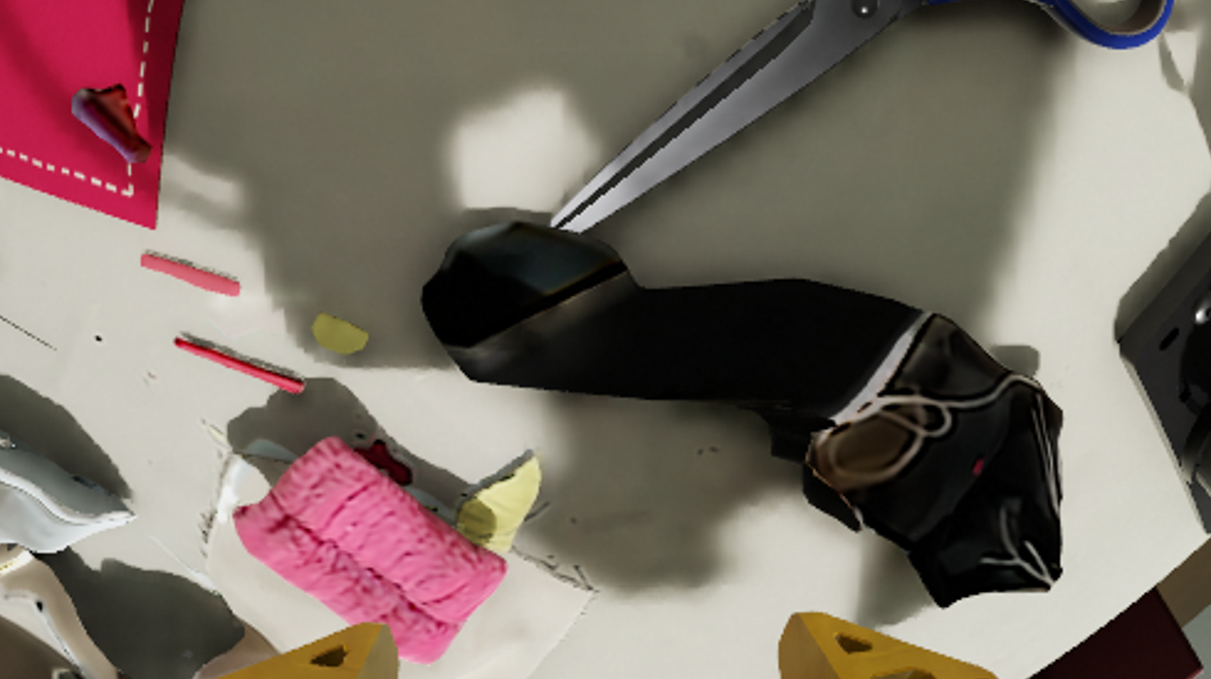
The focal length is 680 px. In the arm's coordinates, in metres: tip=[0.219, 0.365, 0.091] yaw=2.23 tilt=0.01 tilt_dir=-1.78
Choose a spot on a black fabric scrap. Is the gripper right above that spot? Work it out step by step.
Black fabric scrap: at (888, 458)
Where the gripper would land: (585, 377)
Offset right in the image ≈ 0.083 m
Offset up in the image ≈ -0.012 m
Image right, in the arm's axes = (cos(yaw), sin(yaw)) = (cos(2.23), sin(2.23)) = (-0.612, 0.790)
Image up, in the arm's axes = (-sin(yaw), cos(yaw)) = (-0.790, -0.612)
Move = offset right · image right + offset up · image up = 0.083 · (-0.612, 0.790) + (-0.012) · (-0.790, -0.612) = (-0.041, 0.073) m
Target = tip + move = (0.219, 0.365) + (-0.041, 0.073) = (0.178, 0.438) m
Distance to move = √((-0.041)² + 0.073²) = 0.084 m
Lined up (within 0.02 m)? 0.084 ≥ 0.02, so no
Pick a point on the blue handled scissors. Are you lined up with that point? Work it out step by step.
Blue handled scissors: at (839, 8)
Where the gripper would land: (585, 377)
Offset right in the image ≈ 0.055 m
Offset up in the image ≈ 0.098 m
Image right, in the arm's axes = (cos(yaw), sin(yaw)) = (cos(2.23), sin(2.23)) = (-0.612, 0.790)
Image up, in the arm's axes = (-sin(yaw), cos(yaw)) = (-0.790, -0.612)
Move = offset right · image right + offset up · image up = 0.055 · (-0.612, 0.790) + 0.098 · (-0.790, -0.612) = (-0.111, -0.017) m
Target = tip + move = (0.219, 0.365) + (-0.111, -0.017) = (0.108, 0.348) m
Distance to move = √((-0.111)² + (-0.017)²) = 0.112 m
Lined up (within 0.02 m)? 0.112 ≥ 0.02, so no
